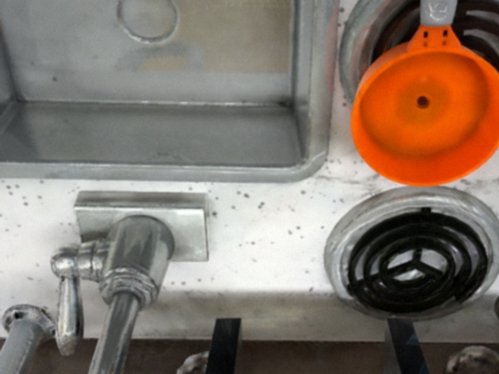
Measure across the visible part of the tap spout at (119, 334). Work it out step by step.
Actual size: about 1.8 cm
Edges: (101, 330), (131, 338)
Apparent size = sqrt((131 - 101)^2 + (338 - 330)^2) = 31 px
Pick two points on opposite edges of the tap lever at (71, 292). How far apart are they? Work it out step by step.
Actual size: about 7.6 cm
Edges: (69, 357), (74, 242)
Apparent size = sqrt((74 - 69)^2 + (357 - 242)^2) = 115 px
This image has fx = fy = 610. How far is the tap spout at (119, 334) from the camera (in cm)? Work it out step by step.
Depth = focal length * actual size / apparent size = 610 * 1.8 / 31 = 35.4 cm
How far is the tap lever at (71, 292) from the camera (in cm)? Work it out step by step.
Depth = focal length * actual size / apparent size = 610 * 7.6 / 115 = 40.3 cm
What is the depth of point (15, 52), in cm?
44.5
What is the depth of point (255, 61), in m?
0.449
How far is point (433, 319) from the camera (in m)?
0.495
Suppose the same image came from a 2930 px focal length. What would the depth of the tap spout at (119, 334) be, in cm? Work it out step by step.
Depth = focal length * actual size / apparent size = 2930 * 1.8 / 31 = 170.1 cm
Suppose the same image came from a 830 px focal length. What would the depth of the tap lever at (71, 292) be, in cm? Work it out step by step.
Depth = focal length * actual size / apparent size = 830 * 7.6 / 115 = 54.9 cm
